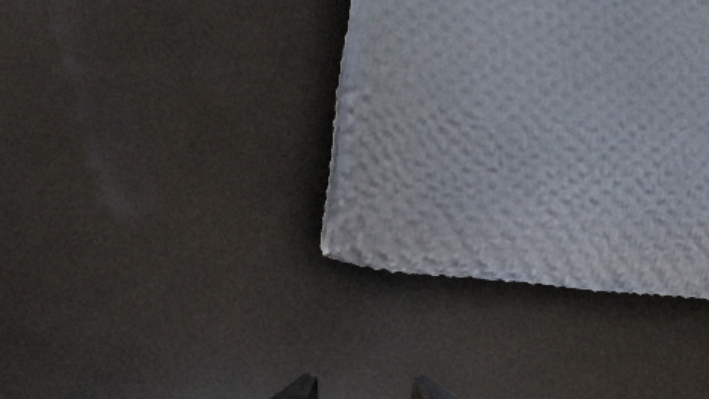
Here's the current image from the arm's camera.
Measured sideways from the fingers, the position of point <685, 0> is 10.3 centimetres to the right.
